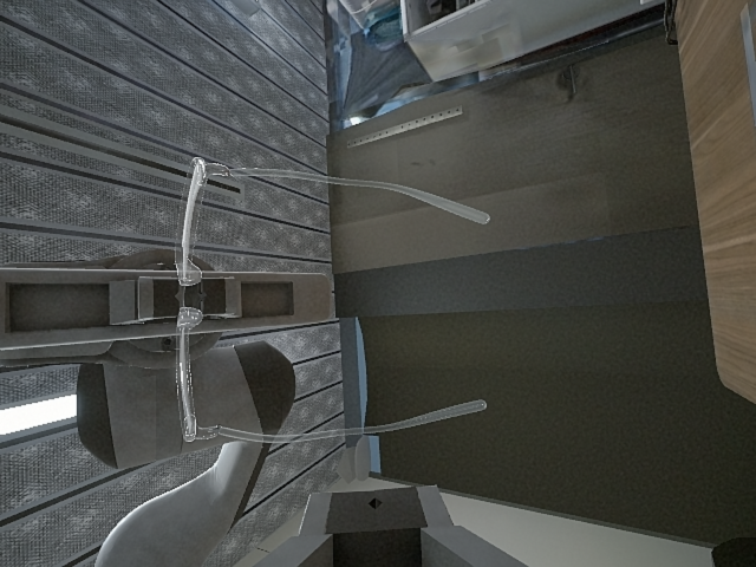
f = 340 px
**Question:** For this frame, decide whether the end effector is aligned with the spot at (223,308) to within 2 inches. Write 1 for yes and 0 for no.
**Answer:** 0

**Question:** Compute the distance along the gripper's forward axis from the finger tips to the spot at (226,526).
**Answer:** ~13.3 inches

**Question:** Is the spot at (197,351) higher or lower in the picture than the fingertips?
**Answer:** higher

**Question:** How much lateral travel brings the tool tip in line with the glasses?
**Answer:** 2.8 inches to the left

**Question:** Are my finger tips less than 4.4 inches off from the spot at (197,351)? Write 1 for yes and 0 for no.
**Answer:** 0

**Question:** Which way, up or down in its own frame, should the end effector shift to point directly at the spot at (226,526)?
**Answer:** down

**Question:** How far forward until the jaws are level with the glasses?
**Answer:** ~2.1 inches

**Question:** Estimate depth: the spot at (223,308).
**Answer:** ~6.3 inches

